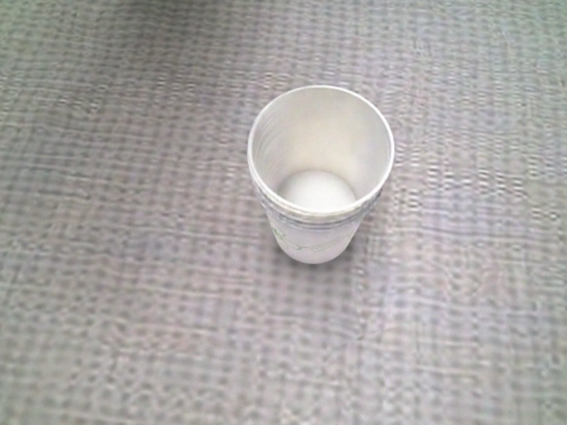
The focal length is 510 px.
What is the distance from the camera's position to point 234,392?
11.95 inches

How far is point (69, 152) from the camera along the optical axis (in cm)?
37.2

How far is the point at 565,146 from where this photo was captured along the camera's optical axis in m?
0.36

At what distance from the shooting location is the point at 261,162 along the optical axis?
10.80 inches

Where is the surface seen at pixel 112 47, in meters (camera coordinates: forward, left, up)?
(0.409, 0.137, 0.132)

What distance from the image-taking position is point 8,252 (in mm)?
342

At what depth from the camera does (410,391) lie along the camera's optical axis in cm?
30.1

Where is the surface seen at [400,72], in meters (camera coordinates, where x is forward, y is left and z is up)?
(0.392, -0.089, 0.108)

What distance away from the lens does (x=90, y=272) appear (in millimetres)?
335

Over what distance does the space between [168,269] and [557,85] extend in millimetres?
314

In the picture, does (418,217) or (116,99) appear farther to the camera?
(116,99)

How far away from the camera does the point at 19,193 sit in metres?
0.36

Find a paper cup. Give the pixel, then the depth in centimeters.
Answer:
[269, 203], 24.7 centimeters

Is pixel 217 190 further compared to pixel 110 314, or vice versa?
pixel 217 190

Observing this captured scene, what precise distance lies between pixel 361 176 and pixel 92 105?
0.717 feet

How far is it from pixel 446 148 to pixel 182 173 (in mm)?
189

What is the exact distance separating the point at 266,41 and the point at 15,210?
22.5 centimetres

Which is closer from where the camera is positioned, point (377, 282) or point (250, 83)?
point (377, 282)
